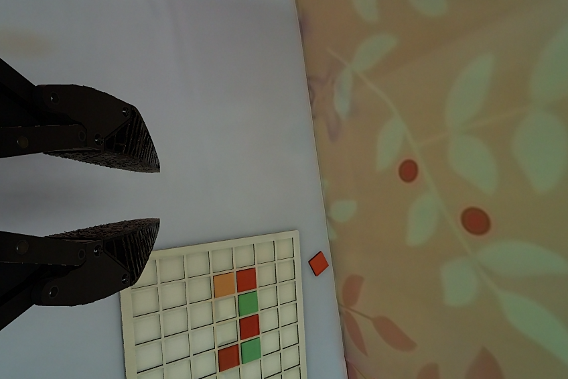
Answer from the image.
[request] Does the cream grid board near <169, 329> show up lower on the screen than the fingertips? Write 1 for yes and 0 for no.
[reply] 1
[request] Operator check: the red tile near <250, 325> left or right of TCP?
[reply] right
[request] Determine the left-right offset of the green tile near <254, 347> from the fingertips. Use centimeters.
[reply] 3.2 to the right
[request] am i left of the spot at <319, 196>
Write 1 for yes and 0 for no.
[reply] 1
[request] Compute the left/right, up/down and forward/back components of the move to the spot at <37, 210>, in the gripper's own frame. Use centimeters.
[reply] 14.7 to the left, 1.3 down, 7.3 forward
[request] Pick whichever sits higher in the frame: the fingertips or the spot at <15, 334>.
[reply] the fingertips
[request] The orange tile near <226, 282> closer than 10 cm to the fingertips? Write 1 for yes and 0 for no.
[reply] 0
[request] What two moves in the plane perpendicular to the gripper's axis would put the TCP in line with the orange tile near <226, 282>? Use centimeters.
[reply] 0.3 to the right, 10.2 down
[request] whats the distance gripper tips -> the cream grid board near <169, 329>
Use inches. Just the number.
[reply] 8.2
